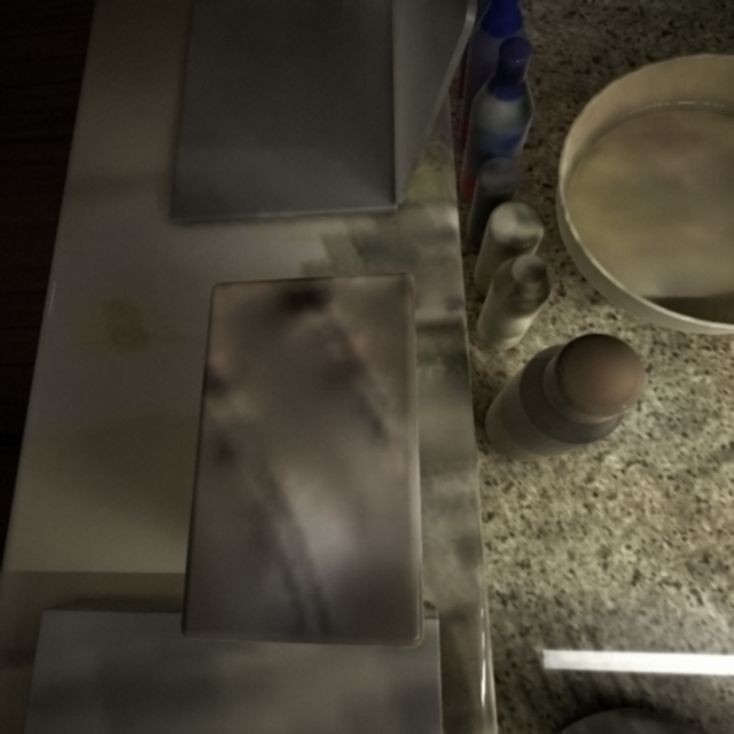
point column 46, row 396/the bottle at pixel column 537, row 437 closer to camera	The bottle at pixel column 537, row 437.
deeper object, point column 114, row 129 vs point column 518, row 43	Point column 114, row 129.
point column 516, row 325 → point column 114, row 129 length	467 mm.
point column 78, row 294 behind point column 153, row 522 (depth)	64 mm.
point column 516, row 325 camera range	456 mm.
